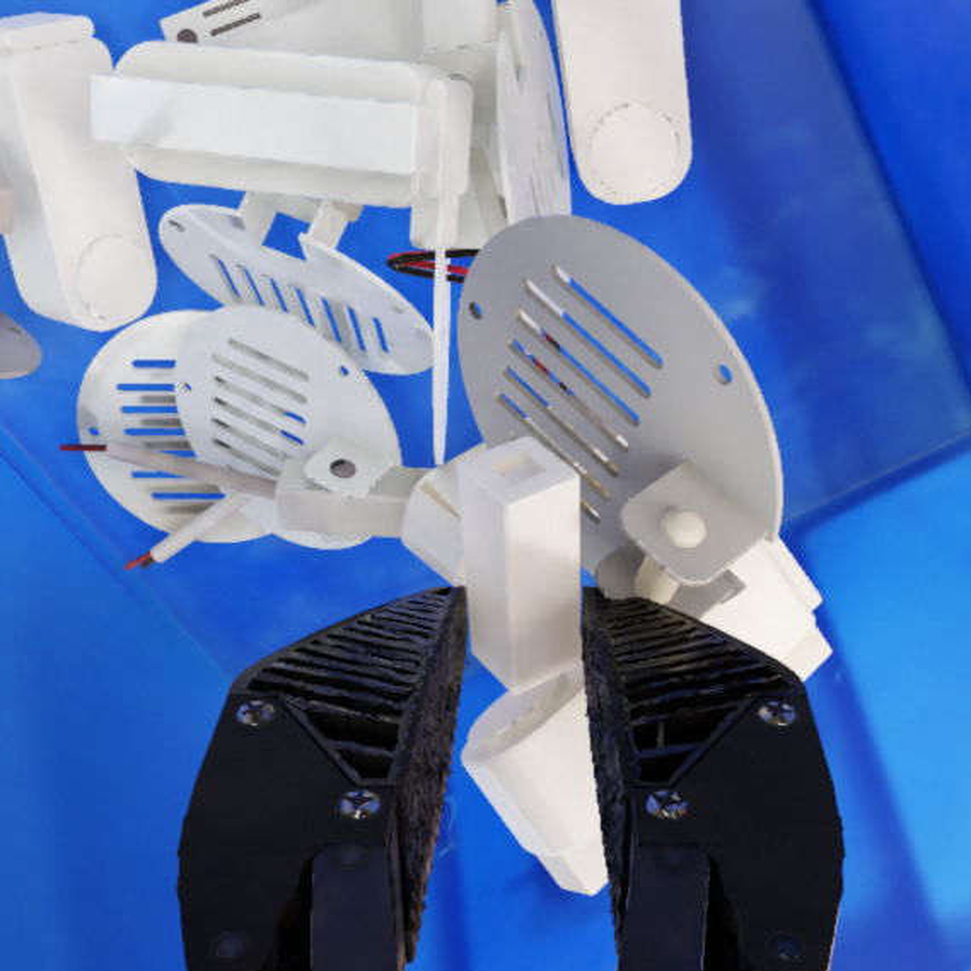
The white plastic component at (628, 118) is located 131 mm from the end effector's fingertips.
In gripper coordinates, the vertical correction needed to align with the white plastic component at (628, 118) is 69 mm up.
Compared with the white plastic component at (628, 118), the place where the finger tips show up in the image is lower.
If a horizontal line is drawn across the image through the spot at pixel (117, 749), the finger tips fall above it.
